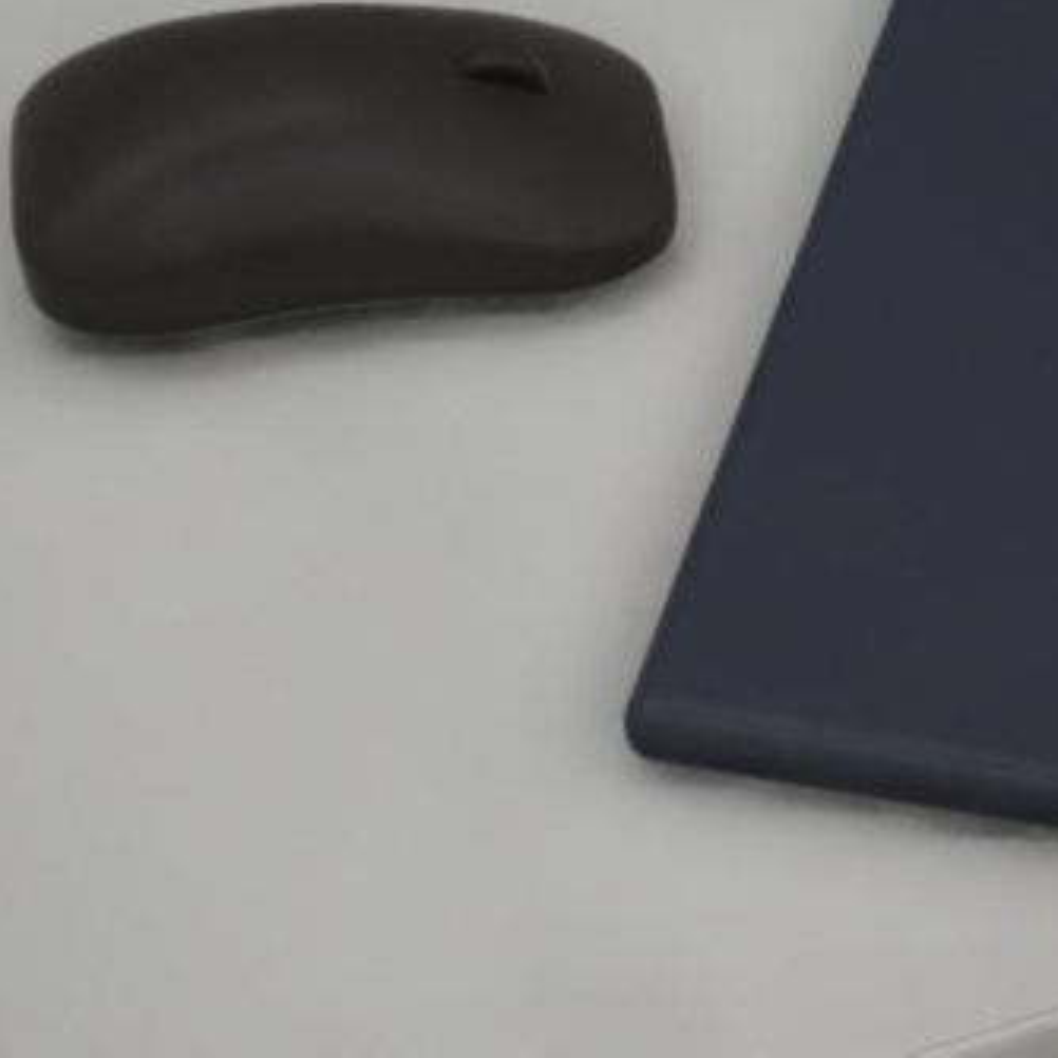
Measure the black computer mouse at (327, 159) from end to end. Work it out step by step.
True size ≈ 10.9 cm
Endpoints: (10, 193), (664, 123)
Size in pixels = √((664 - 10)² + (193 - 123)²) = 658 px
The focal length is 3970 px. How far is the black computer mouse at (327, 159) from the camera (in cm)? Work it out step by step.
Depth = focal length × true size / size in pixels = 3970 × 10.9 / 658 = 65.8 cm
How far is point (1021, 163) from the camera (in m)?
0.668
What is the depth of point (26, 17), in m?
0.724
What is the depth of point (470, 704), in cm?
59.8
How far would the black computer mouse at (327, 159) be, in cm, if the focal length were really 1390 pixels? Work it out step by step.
Depth = focal length × true size / size in pixels = 1390 × 10.9 / 658 = 23.0 cm
